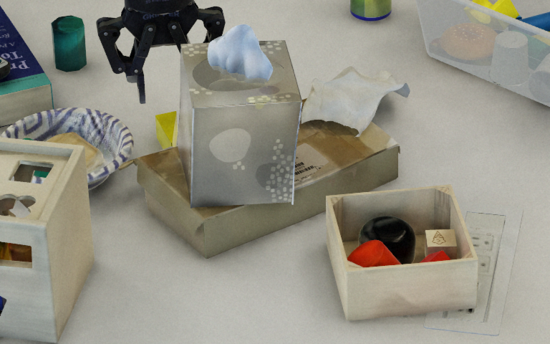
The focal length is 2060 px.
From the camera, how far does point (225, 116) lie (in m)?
2.04

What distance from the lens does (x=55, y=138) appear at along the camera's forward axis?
2285 millimetres

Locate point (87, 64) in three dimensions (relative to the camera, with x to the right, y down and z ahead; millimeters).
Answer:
(-224, -129, 2456)

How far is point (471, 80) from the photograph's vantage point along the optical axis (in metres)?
2.41

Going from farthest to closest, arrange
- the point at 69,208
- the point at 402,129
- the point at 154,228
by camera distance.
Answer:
the point at 402,129, the point at 154,228, the point at 69,208

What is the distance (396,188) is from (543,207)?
16.0 centimetres

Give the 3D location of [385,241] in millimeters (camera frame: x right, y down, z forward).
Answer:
(112, 70, 2075)

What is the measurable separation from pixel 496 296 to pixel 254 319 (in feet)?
0.80

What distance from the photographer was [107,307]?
206.3 cm

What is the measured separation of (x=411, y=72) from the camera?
2.42 m

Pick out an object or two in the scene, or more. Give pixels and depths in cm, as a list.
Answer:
- green cylinder (71, 48): 242.5 cm
- tissue box (237, 76): 207.8 cm
- wooden shape sorter cube (52, 276): 197.6 cm
- yellow block (162, 122): 229.2 cm
- white napkin (339, 103): 225.5 cm

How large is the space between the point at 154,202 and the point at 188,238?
0.06 m

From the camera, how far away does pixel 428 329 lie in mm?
2024

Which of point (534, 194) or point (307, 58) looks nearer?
point (534, 194)

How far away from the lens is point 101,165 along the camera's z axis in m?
2.25

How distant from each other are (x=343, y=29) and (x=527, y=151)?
33.9 cm

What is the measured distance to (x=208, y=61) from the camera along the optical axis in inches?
82.23

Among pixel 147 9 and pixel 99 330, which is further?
pixel 147 9
